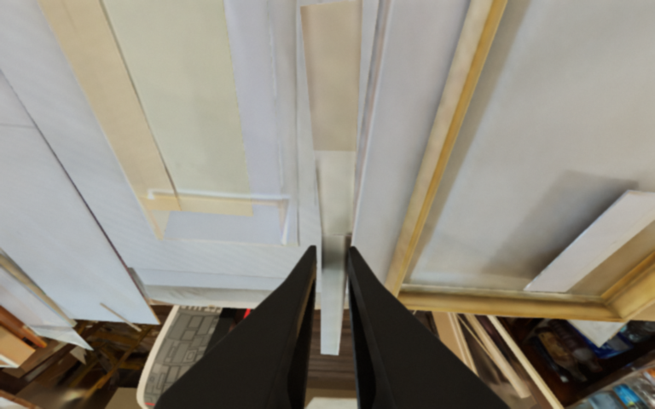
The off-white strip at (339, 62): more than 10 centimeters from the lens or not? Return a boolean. false
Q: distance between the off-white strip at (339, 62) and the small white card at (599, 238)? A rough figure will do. I get 21 centimeters.
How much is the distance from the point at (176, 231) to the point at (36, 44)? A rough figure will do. Roughly 12 centimeters in a straight line.
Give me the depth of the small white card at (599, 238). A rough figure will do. The camera is 15 centimeters from the small white card at (599, 238).
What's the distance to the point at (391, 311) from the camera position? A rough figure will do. 6 centimeters.
